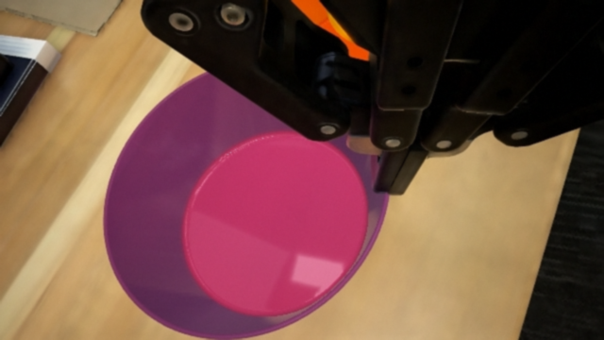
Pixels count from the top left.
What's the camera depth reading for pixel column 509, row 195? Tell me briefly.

Maybe 24.3 centimeters.

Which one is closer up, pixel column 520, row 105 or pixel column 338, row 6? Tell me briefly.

Pixel column 338, row 6 is closest.

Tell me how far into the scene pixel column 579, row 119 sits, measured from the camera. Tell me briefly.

Roughly 10.9 centimeters.

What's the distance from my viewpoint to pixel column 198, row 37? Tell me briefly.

Maybe 8.5 centimeters.

